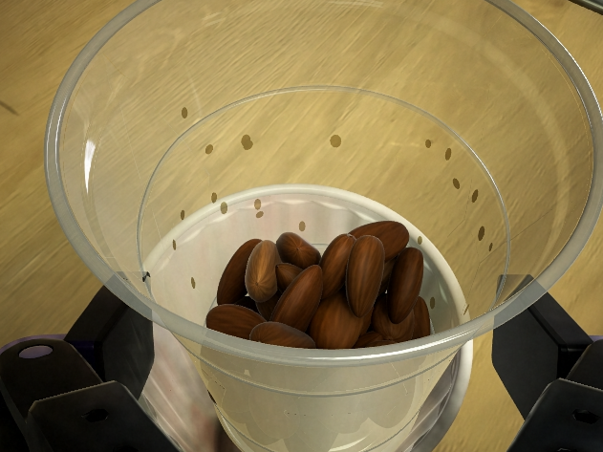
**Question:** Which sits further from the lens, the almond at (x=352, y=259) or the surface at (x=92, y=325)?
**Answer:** The almond at (x=352, y=259).

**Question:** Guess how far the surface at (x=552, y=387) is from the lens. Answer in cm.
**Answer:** Around 8.5 cm.

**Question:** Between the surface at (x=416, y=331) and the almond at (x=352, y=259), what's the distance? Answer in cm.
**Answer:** Around 3.7 cm.

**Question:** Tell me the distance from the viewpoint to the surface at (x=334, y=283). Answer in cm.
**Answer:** Around 18.3 cm.

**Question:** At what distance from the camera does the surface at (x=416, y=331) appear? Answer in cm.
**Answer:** Around 20.0 cm.

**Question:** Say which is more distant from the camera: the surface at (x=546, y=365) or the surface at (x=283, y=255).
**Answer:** The surface at (x=283, y=255).

